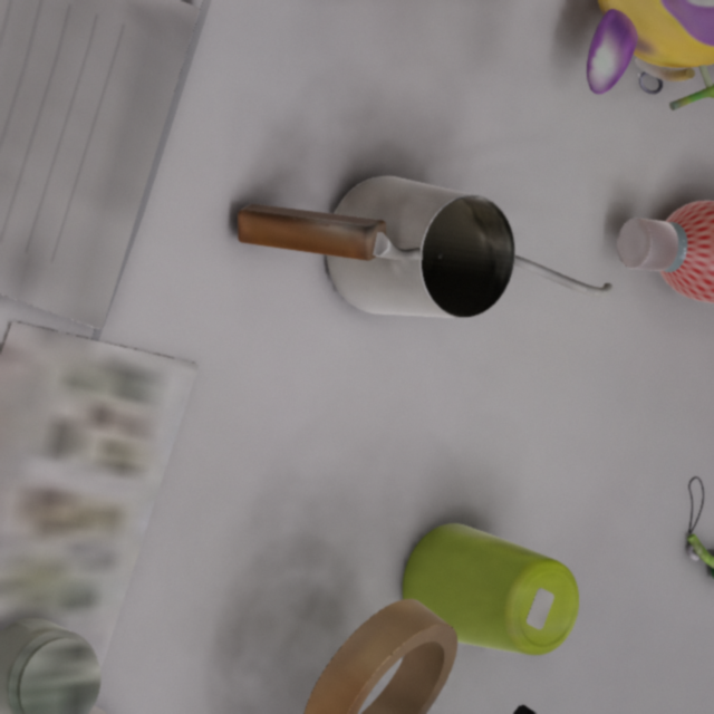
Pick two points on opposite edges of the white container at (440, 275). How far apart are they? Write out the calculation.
Physical span ≈ 7.3 cm
Edge pixels: (421, 315), (429, 184)
Span in pixels = √((429 - 421)² + (315 - 184)²) = 131 px
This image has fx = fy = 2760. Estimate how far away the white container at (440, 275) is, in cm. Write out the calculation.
Depth = focal length · physical span / span in pixels = 2760 · 7.3 / 131 = 153.8 cm
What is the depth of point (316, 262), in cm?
154.3
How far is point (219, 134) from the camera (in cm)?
149.2
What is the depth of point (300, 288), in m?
1.54
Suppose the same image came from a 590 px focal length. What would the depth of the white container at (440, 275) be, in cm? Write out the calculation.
Depth = focal length · physical span / span in pixels = 590 · 7.3 / 131 = 32.9 cm
